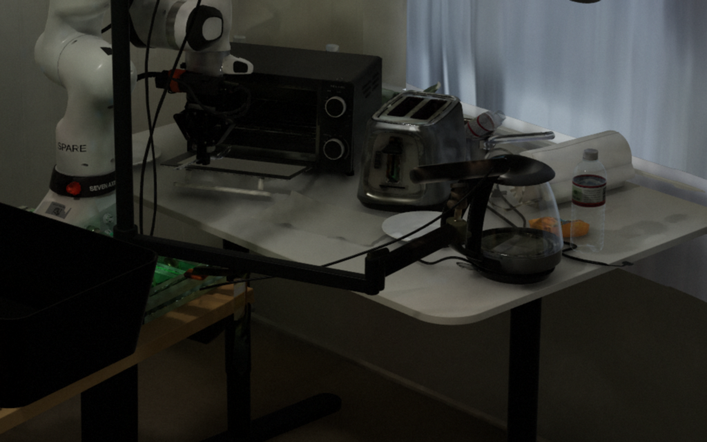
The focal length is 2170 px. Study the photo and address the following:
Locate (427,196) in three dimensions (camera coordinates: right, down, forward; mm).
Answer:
(145, -48, 4242)

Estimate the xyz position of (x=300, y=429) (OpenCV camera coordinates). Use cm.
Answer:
(-12.3, 48.6, 505.8)

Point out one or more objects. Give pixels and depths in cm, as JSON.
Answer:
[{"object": "clear water bottle", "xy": [585, 216], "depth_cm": 404.6}]

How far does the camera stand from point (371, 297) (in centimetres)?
390.7

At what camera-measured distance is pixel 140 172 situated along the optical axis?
14.773 ft

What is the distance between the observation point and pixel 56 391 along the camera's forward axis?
11.496 ft

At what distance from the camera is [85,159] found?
153.27 inches

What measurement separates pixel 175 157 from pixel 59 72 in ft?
2.090

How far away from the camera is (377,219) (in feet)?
13.929

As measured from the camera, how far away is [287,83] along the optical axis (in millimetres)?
4450

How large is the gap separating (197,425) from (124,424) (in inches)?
37.16

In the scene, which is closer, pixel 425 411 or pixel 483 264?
pixel 483 264

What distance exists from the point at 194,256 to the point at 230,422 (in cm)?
134.7

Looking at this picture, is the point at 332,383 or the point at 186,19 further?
the point at 332,383

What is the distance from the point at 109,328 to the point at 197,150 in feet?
2.561

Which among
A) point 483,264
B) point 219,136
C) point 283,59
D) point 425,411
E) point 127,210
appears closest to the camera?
point 127,210

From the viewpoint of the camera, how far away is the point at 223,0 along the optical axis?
417.7cm

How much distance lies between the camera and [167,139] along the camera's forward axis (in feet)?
15.433
